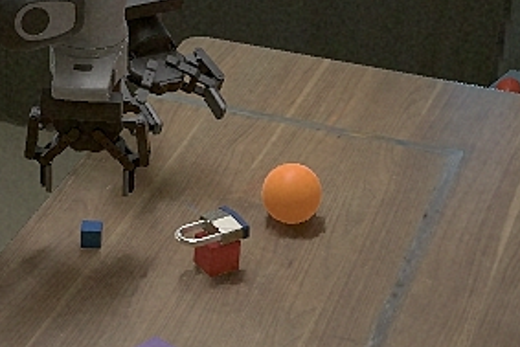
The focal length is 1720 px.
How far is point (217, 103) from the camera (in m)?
2.14
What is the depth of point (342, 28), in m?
3.80
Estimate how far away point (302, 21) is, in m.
3.80
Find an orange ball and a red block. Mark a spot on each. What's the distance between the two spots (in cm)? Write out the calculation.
Orange ball: pixel (285, 201), depth ~ 211.3 cm
Red block: pixel (214, 256), depth ~ 202.9 cm
Difference across the image ~ 11.3 cm
Depth difference = 211.3 - 202.9 = 8.4 cm
Total distance = sqrt(difference across the image**2 + depth difference**2) = sqrt(11.3**2 + 8.4**2) = 14.1 cm
